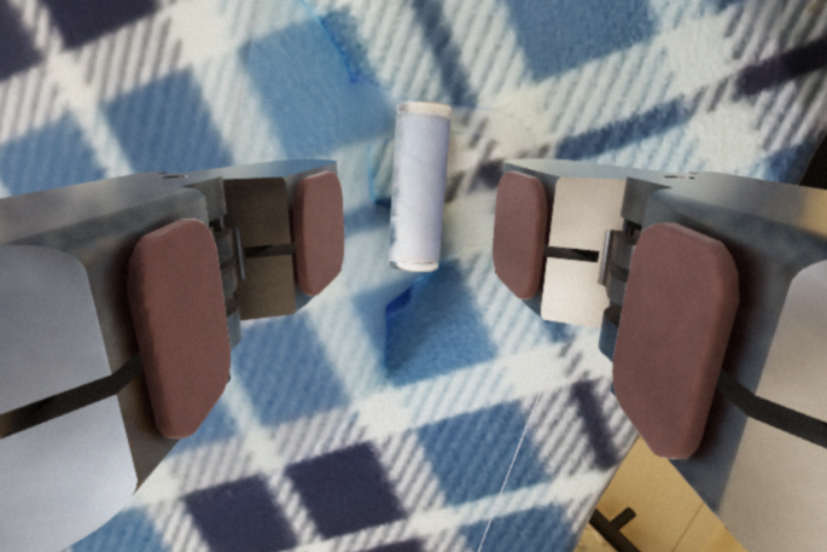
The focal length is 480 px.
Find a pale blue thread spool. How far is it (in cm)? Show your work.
Pixel: (413, 191)
Edges: (413, 271), (424, 101)
Size in the image = sqrt((424 - 413)^2 + (271 - 101)^2) = 170 px
Physical size ≈ 6.3 cm
Distance = focal length * physical size / size in the image = 480 * 6.3 / 170 = 17.8 cm
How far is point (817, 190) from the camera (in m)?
0.072
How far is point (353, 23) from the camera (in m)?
0.189
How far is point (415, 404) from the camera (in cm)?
22.6
